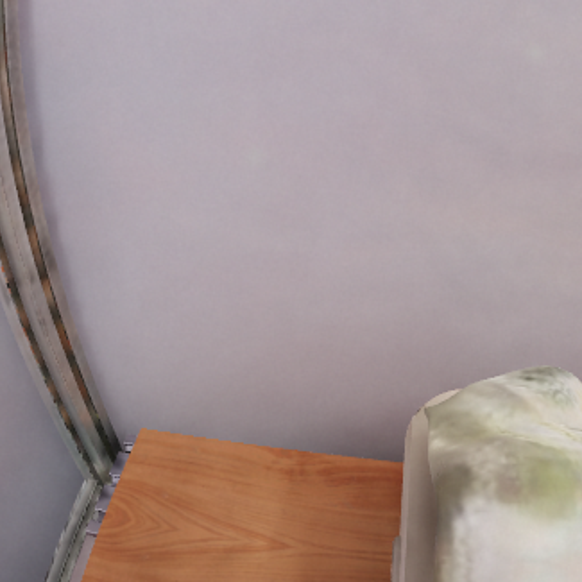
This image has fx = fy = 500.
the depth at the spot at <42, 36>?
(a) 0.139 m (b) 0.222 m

b

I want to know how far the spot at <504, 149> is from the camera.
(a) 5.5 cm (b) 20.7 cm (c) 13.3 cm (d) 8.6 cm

b

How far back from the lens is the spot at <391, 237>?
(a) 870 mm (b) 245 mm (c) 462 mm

b

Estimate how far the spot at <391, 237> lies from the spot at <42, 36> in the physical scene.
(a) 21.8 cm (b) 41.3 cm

a

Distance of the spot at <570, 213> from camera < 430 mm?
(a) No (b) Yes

b

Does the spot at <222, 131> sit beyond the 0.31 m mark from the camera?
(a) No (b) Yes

a

